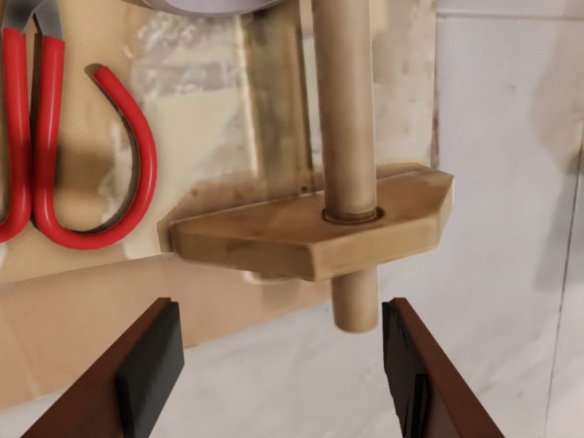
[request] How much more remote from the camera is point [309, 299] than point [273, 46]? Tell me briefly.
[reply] 71 millimetres behind.
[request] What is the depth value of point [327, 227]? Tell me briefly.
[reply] That's 187 millimetres.
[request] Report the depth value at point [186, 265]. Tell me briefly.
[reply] 243 millimetres or so.
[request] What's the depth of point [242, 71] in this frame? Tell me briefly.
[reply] It's about 206 millimetres away.
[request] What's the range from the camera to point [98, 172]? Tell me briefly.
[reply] Looks like 198 millimetres.
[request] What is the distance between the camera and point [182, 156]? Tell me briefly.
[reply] The camera is 208 millimetres from point [182, 156].
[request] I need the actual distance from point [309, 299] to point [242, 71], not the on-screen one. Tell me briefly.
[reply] About 173 millimetres.
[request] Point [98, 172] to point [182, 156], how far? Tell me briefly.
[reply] It comes to 45 millimetres.
